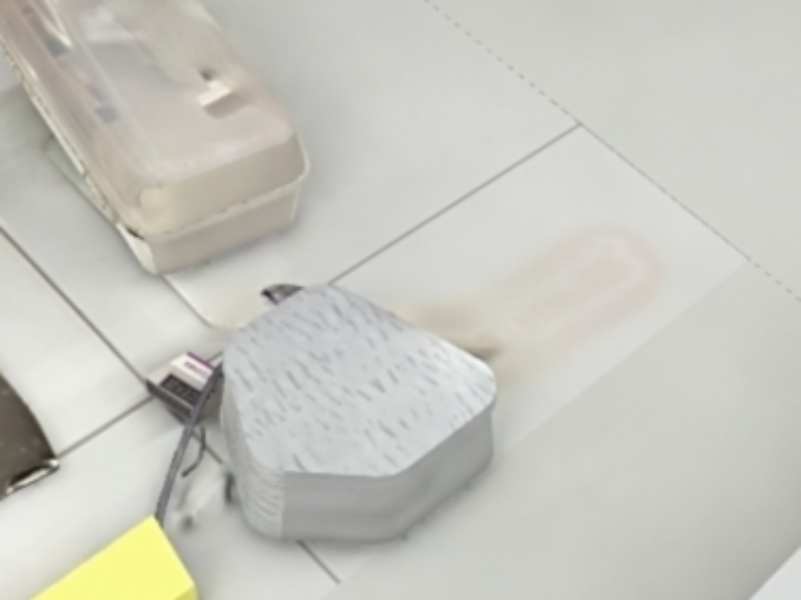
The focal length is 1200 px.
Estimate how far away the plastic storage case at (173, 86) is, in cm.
98.0
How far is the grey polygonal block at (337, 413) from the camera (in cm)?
88.1
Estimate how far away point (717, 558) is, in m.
0.944
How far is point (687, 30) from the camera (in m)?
1.307
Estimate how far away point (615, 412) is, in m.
1.006
